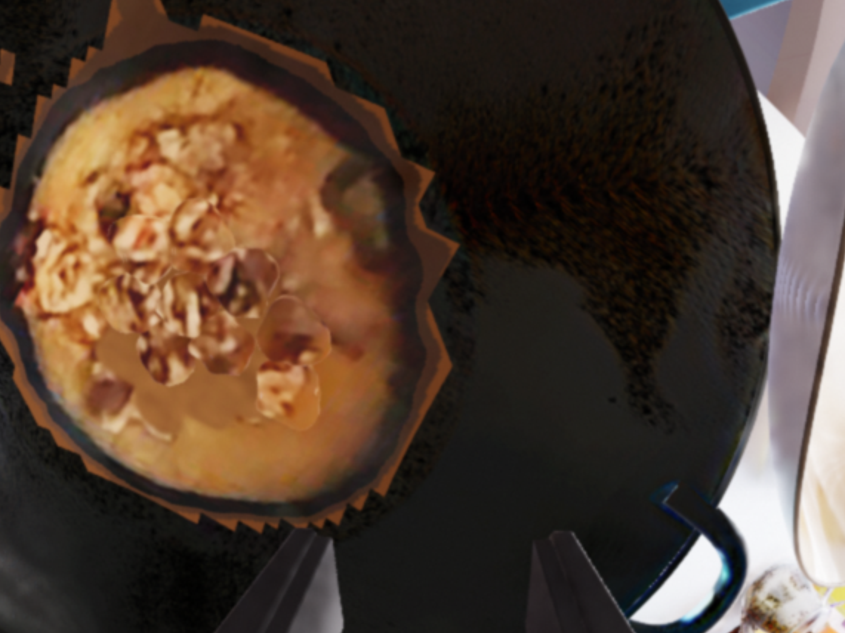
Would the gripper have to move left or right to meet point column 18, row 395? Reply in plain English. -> In this image, point column 18, row 395 sits on the gripper's left.
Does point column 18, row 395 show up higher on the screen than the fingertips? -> Yes.
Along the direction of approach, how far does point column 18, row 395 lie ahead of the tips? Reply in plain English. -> The axial distance from the jaws to point column 18, row 395 is 8.7 cm.
